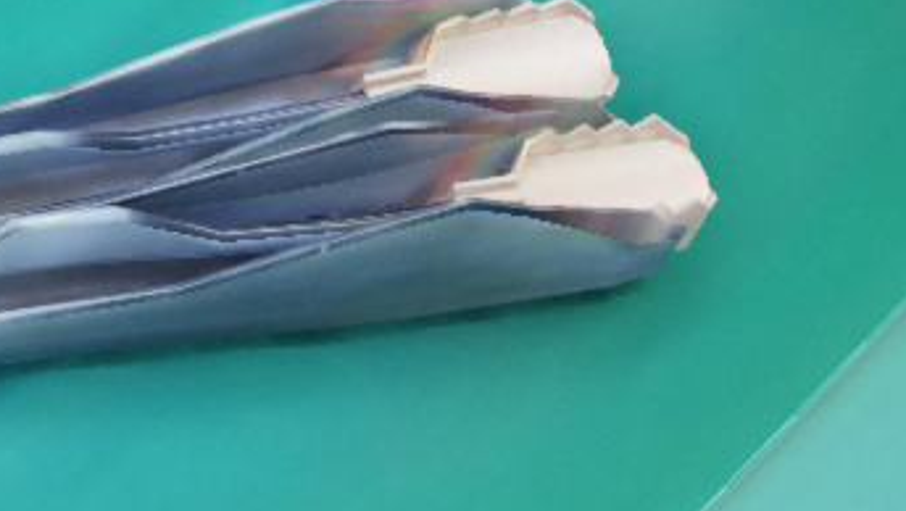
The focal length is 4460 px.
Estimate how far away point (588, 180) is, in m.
0.679
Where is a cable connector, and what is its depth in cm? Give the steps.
Location: (67, 254)
Opposite edges: (239, 23), (287, 331)
Span in the image = √((287 - 239)² + (331 - 23)²) = 312 px
True span ≈ 4.6 cm
Distance from the camera = focal length × true span / span in the image = 4460 × 4.6 / 312 = 65.8 cm
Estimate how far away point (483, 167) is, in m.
0.682
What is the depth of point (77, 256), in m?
0.640
